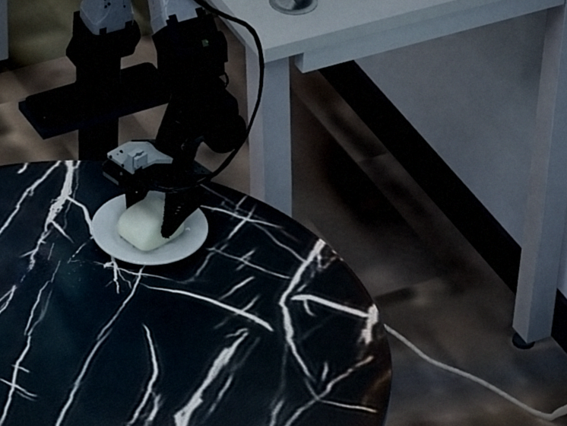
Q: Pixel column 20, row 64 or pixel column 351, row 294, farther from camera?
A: pixel column 20, row 64
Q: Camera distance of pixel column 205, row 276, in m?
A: 3.73 meters
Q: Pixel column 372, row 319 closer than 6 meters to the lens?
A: yes
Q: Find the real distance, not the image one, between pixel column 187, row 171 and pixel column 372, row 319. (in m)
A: 0.31 meters
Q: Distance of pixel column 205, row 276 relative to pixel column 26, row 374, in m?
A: 0.30 meters
